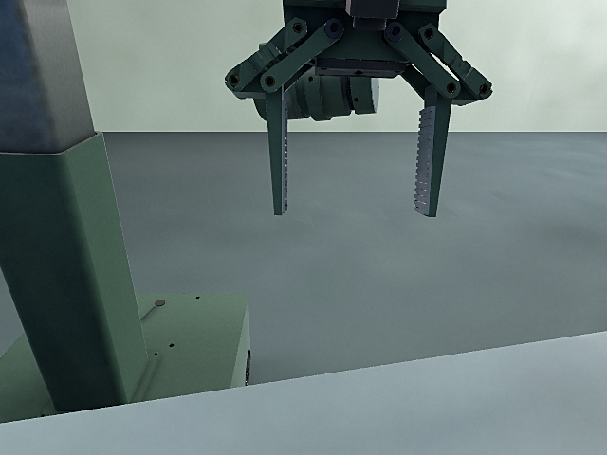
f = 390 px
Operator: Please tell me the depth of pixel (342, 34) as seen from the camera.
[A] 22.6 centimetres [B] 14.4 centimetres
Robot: A
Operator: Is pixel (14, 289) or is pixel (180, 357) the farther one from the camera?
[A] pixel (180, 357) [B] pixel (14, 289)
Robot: A
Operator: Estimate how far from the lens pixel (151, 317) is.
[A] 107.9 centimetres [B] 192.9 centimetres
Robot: A
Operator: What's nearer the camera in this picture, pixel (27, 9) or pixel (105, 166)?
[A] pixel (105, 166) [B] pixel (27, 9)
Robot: B
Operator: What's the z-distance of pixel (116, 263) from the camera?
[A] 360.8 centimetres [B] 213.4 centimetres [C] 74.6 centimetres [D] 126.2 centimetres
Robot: C
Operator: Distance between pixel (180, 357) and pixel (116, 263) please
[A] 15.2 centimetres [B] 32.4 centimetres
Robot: B
